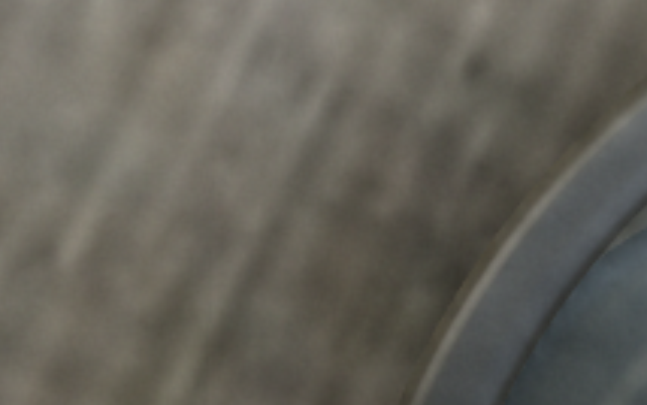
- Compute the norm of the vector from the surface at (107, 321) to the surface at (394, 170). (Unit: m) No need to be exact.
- 0.04 meters
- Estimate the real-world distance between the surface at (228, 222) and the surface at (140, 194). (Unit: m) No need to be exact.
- 0.01 meters
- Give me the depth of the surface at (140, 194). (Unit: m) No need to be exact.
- 0.18 meters
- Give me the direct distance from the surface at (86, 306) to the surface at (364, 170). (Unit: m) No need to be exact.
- 0.04 meters
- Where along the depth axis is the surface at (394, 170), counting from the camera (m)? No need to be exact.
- 0.19 meters
